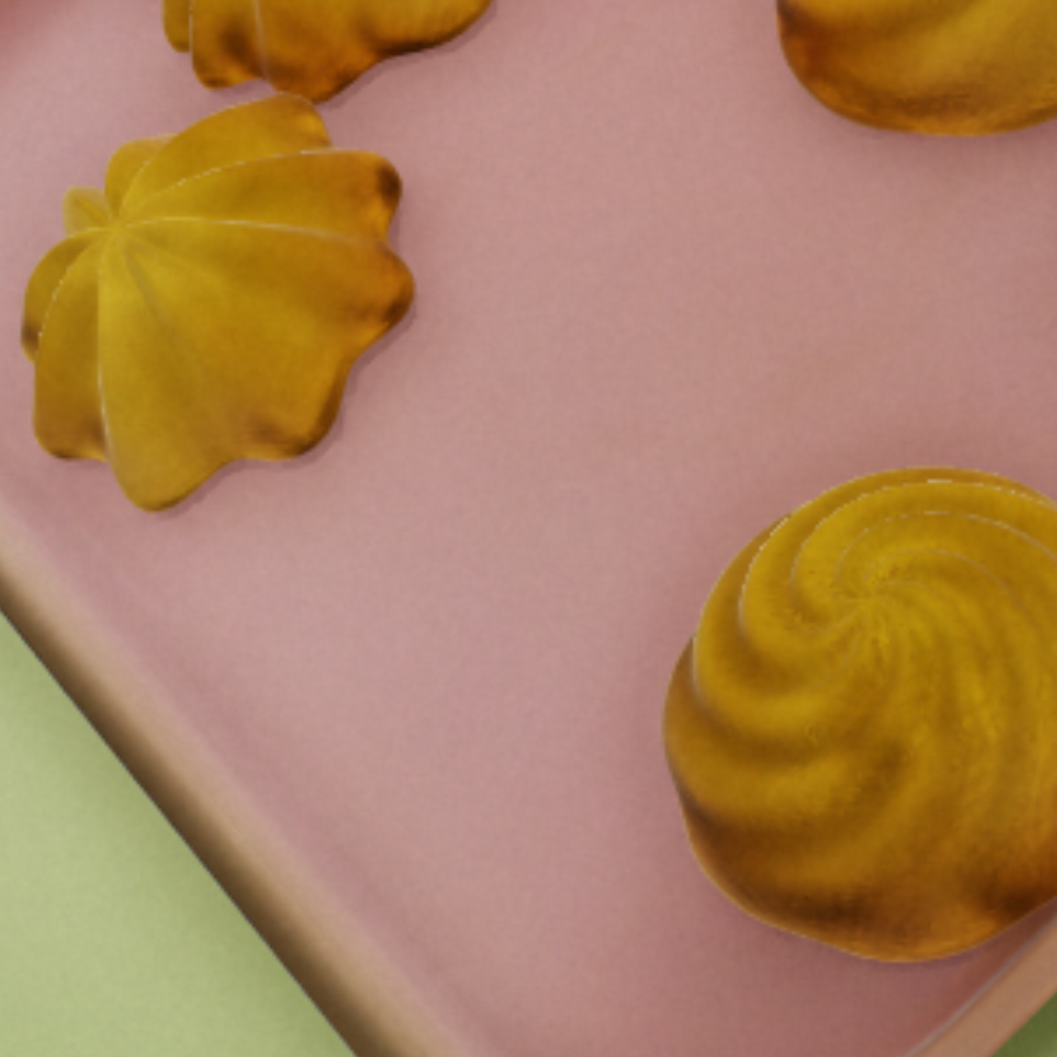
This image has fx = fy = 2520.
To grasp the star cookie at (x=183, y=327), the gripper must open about 1.3 inches.
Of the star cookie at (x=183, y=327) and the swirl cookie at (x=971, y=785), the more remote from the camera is the star cookie.
